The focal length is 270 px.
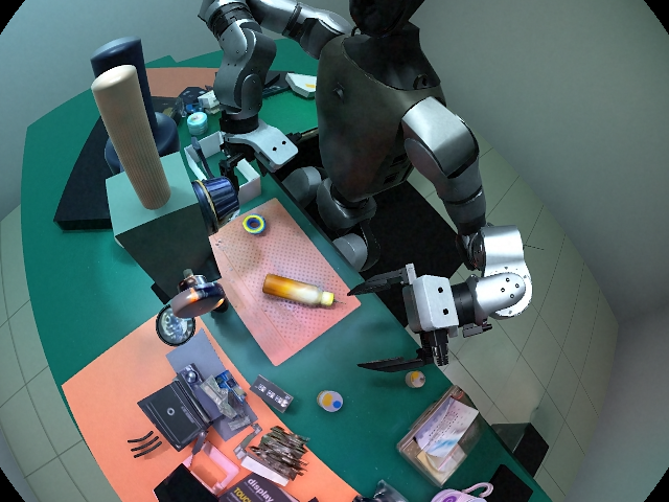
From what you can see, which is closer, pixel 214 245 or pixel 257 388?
pixel 257 388

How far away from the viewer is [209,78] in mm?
688

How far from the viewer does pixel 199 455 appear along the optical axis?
1.009ft

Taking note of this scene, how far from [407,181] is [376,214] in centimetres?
40.5

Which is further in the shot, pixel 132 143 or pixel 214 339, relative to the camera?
pixel 214 339

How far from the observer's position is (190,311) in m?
0.228

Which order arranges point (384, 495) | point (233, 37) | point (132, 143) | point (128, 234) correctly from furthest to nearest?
point (384, 495), point (233, 37), point (128, 234), point (132, 143)

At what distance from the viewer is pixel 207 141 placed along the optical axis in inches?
20.45

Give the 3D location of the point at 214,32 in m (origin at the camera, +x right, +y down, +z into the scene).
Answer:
(-0.162, -0.295, 0.264)

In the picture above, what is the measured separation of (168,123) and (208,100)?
16.73 inches

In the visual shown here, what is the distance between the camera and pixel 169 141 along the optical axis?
24.9cm

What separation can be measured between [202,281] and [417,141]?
277 mm

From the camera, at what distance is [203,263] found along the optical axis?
0.830ft

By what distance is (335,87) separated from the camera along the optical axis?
0.341 meters

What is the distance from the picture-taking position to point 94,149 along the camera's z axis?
44.3 centimetres

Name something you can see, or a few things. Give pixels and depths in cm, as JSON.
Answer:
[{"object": "black box", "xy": [191, 409], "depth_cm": 29.9}, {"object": "grey mat", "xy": [205, 364], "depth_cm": 37.6}]

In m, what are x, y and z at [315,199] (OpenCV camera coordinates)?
(-0.052, -0.139, 0.728)

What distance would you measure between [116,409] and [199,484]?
18.9 cm
